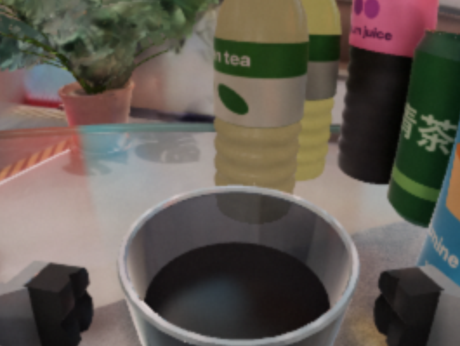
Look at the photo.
[request] For this frame, decide whether the end effector is aligned with the spot at pixel (448,251) to within 2 inches.
[reply] No
[request] How far does the hand need to go straight ahead to be even with the spot at pixel (448,251)? Tell me briefly.
[reply] The spot at pixel (448,251): 1.8 inches.
